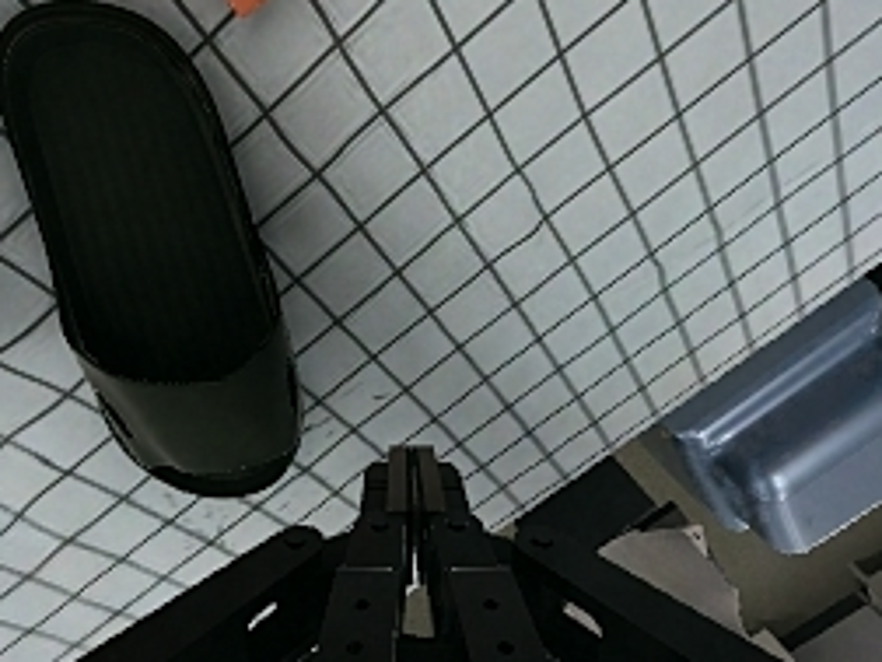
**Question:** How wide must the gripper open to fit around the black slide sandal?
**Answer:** around 94mm

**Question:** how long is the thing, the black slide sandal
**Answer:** around 273mm

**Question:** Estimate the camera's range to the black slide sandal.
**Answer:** around 243mm

